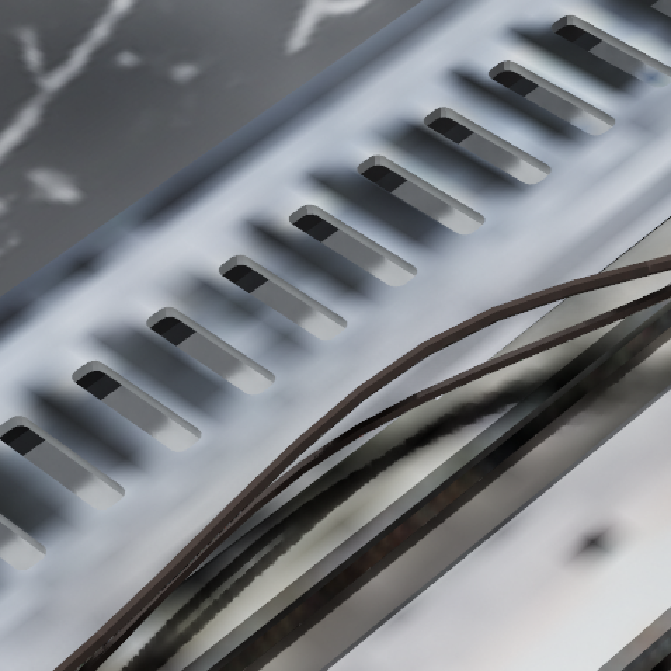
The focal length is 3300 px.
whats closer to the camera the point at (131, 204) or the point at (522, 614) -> point at (522, 614)
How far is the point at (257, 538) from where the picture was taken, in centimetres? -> 33.1
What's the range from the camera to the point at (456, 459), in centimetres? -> 33.7
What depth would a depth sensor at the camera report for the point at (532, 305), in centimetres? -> 33.8
